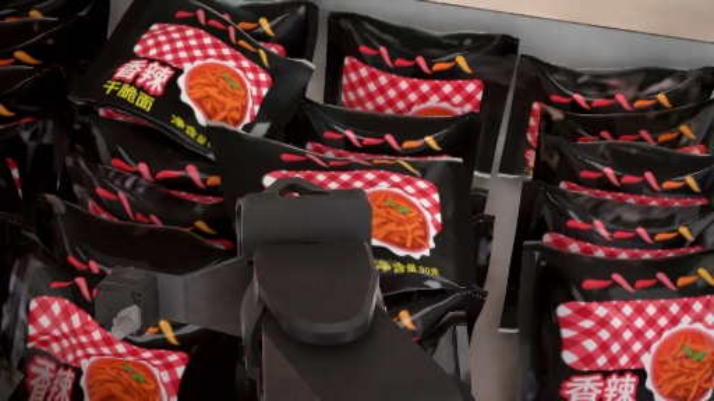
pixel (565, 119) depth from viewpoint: 96 cm
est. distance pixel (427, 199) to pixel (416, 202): 1 cm
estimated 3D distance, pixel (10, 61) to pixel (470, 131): 33 cm
